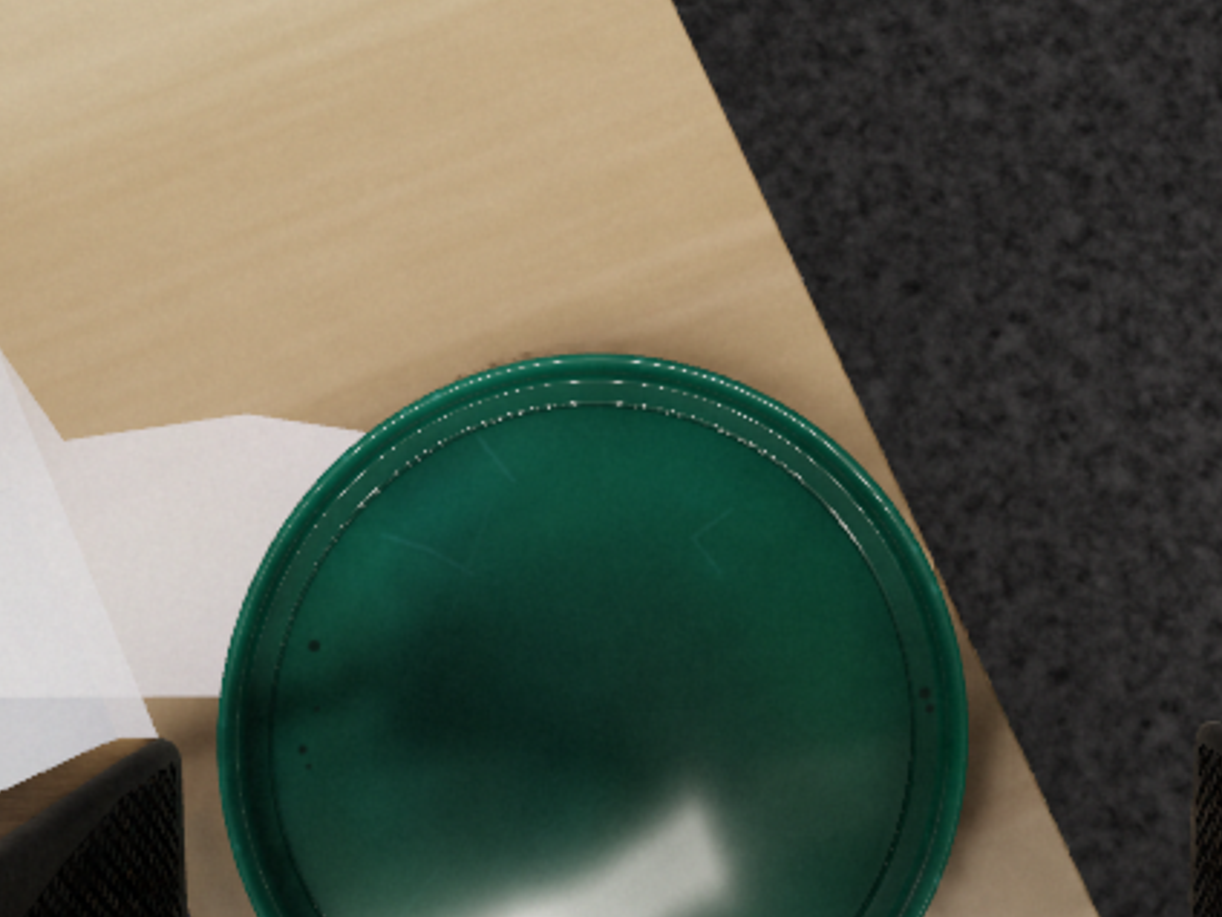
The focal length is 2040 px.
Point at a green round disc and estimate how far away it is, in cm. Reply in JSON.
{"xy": [638, 696], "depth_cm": 24.3}
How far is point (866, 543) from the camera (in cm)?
25.4
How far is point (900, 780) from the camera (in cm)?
24.7
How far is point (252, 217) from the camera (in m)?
0.258
